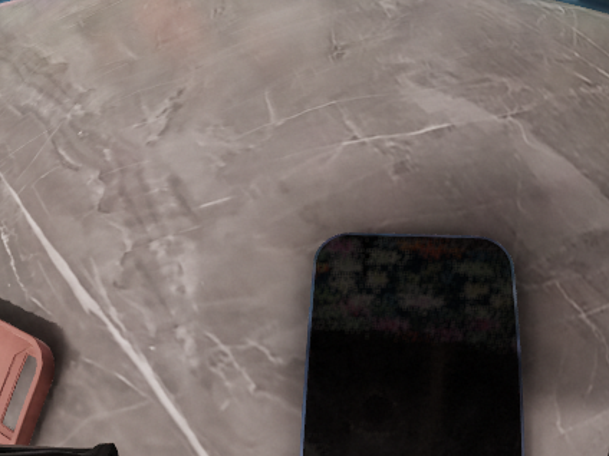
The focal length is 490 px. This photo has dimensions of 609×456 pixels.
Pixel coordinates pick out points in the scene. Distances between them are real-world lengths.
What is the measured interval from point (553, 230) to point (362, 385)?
99mm

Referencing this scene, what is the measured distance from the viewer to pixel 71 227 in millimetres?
209

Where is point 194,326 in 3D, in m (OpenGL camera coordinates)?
(-0.041, -0.036, -0.176)

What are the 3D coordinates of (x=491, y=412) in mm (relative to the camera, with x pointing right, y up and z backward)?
(59, -58, -138)

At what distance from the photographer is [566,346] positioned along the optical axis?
0.501 feet

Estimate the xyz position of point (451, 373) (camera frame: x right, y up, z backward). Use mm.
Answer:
(47, -47, -146)

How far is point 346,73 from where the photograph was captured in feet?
0.768

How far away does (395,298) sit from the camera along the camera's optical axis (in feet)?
0.531

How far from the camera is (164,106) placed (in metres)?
0.239

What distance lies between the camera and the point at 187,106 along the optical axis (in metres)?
0.236

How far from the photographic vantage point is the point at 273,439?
15.2 centimetres

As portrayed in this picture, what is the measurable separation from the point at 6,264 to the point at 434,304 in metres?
0.193

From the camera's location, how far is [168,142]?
225mm

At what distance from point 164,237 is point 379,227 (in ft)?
0.289

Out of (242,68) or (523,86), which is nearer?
(523,86)

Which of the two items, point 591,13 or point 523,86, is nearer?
point 523,86

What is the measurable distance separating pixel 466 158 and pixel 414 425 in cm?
11.5

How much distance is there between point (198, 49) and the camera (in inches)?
10.27

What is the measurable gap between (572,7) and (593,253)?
182 millimetres

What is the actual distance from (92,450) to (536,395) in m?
0.139
